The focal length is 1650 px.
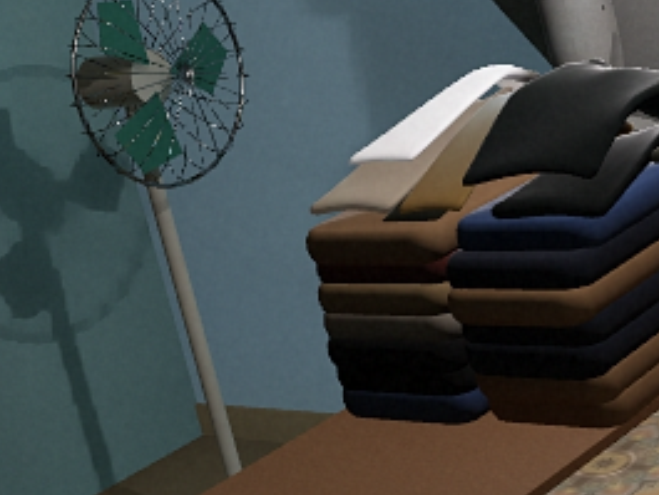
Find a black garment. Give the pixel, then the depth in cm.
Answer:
(573, 110), 194.2 cm

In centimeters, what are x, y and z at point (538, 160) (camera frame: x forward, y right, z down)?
(187.4, 23.9, -10.0)

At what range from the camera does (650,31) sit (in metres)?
2.60

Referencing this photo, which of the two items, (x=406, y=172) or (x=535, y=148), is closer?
(x=535, y=148)

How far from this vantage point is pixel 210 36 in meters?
3.43

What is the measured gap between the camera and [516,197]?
188.8 cm

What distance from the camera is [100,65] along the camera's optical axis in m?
3.39

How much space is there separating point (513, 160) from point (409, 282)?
0.21 meters

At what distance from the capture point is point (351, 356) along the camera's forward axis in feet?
6.86

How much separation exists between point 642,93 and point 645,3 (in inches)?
30.65

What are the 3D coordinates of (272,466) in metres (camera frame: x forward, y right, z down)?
(2.054, -0.070, 0.271)

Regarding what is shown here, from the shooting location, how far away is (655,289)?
1937 mm

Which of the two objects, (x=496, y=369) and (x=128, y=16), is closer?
(x=496, y=369)

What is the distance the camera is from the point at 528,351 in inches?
74.87

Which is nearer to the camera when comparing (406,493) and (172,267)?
(406,493)

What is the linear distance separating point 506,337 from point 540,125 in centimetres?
25.6

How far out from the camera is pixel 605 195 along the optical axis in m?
1.80

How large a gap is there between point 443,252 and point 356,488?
0.30 meters
